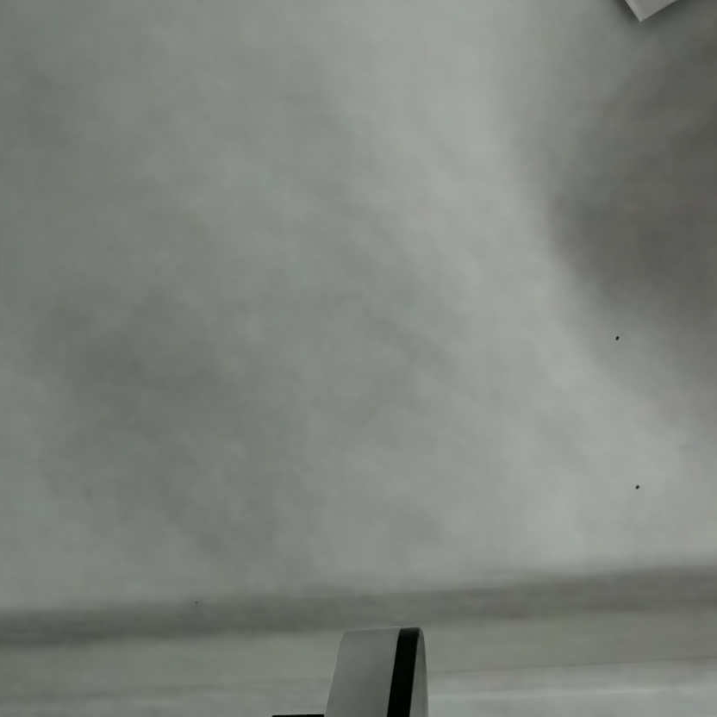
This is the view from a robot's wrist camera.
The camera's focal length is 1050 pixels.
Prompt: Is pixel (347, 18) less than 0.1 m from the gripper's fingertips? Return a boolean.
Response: false

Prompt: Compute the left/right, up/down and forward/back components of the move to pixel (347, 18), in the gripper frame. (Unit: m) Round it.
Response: 0.04 left; 0.03 up; 0.13 forward

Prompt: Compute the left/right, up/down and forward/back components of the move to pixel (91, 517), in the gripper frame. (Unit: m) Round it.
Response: 0.10 left; 0.08 down; 0.11 forward

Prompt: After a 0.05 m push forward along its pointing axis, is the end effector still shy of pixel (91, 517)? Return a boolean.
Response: true

